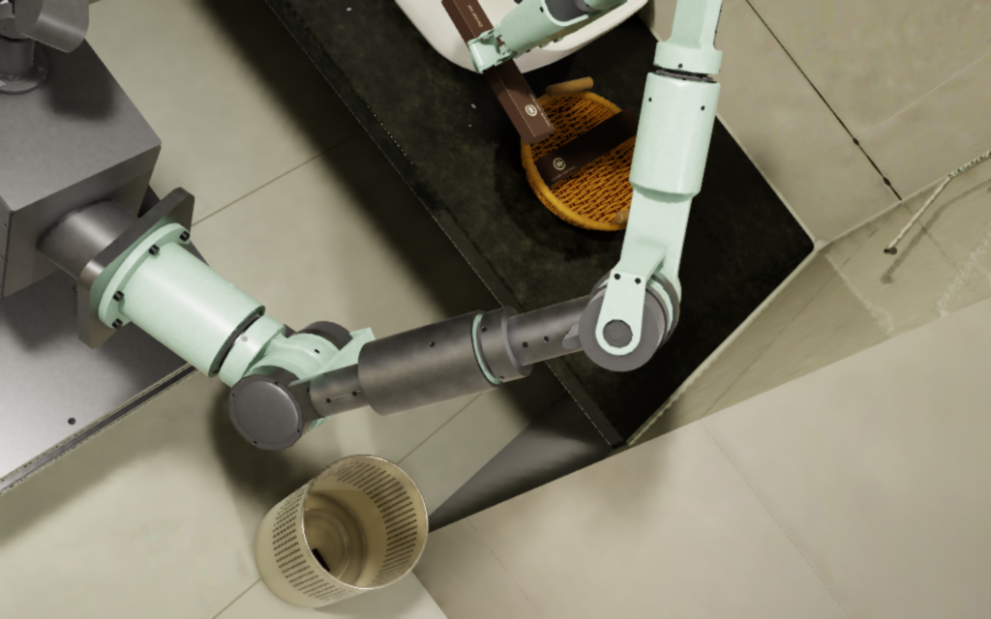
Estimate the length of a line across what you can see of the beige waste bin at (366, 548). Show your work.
True size ~ 21.3 cm
Opposite edges: (303, 485), (381, 587)
Size in pixels = sqrt((381 - 303)**2 + (587 - 485)**2) = 128 px
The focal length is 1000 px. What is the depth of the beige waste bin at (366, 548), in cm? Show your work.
Depth = focal length * true size / size in pixels = 1000 * 21.3 / 128 = 166.4 cm
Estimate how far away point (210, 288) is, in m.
1.017
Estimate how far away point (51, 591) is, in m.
1.571
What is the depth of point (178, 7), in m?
2.053
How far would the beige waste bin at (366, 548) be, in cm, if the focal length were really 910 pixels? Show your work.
Depth = focal length * true size / size in pixels = 910 * 21.3 / 128 = 151.4 cm
